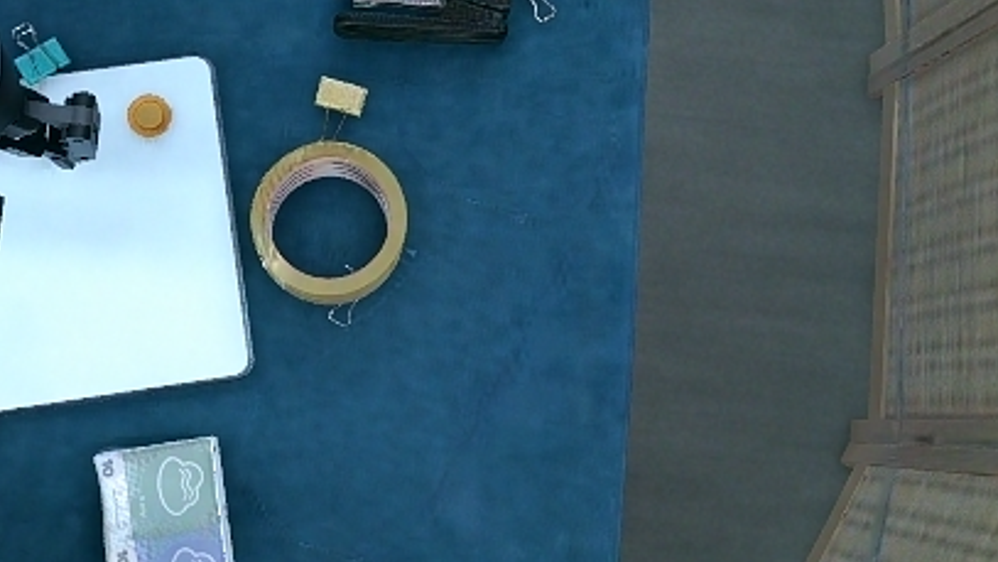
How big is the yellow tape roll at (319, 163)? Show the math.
True size ≈ 10.3 cm
Opposite edges: (328, 142), (328, 304)
Apparent size = 304 - 142 = 162 px
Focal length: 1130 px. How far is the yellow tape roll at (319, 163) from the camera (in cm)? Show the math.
Distance from the camera = focal length · true size / apparent size = 1130 · 10.3 / 162 = 71.8 cm
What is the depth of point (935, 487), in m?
1.25
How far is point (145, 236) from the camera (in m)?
0.76
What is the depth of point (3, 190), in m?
0.76
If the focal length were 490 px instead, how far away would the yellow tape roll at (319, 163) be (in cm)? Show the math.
Distance from the camera = focal length · true size / apparent size = 490 · 10.3 / 162 = 31.2 cm
